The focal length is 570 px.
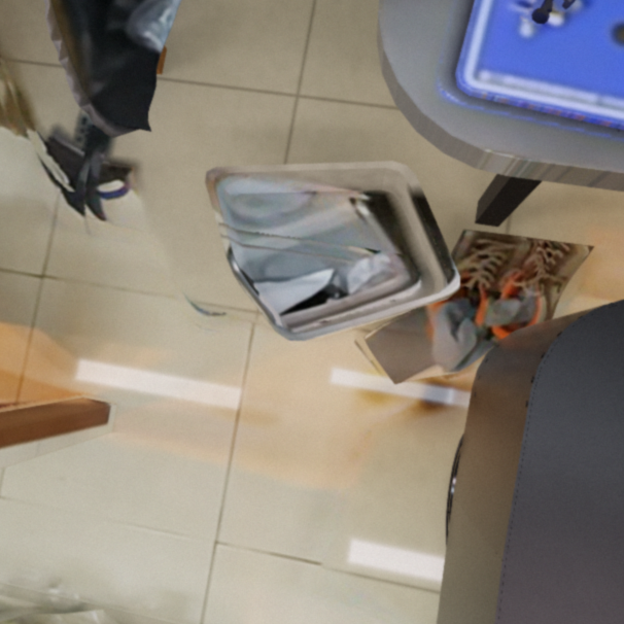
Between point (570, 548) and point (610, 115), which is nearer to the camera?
point (610, 115)

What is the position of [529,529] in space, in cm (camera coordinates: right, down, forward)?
(20.4, 20.4, 53.4)

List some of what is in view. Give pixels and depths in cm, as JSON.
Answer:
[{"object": "grey waste bin", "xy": [300, 246], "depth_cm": 73.3}]

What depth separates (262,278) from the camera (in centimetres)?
74.7

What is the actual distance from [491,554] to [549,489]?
0.309 ft

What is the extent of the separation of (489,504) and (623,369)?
198mm

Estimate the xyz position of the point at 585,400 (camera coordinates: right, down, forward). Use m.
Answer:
(0.259, 0.083, 0.542)

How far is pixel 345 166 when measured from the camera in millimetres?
683

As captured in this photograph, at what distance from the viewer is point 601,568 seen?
20.67 inches

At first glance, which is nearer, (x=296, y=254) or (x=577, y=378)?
(x=577, y=378)

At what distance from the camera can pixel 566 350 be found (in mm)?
548

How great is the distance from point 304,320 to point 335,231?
0.401 feet

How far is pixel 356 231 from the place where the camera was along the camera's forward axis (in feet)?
2.41

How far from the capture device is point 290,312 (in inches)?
29.06

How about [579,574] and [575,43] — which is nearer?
[575,43]

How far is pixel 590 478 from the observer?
53.4 cm

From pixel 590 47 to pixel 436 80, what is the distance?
0.06 m

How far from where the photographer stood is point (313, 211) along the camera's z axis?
2.447 feet
